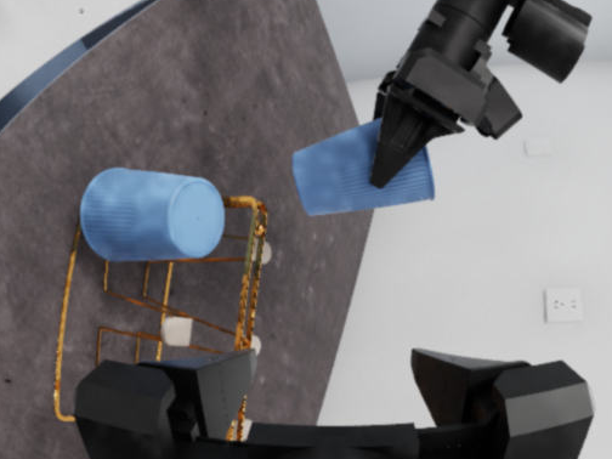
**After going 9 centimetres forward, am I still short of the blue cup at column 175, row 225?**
No.

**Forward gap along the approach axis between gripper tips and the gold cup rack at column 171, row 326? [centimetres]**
About 3.8 centimetres.

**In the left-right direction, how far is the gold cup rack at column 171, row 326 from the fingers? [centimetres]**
Left by 11.0 centimetres.

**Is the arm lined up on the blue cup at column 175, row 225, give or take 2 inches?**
No.

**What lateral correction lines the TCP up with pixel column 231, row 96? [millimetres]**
Left by 152 millimetres.

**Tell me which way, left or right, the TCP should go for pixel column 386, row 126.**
Right.

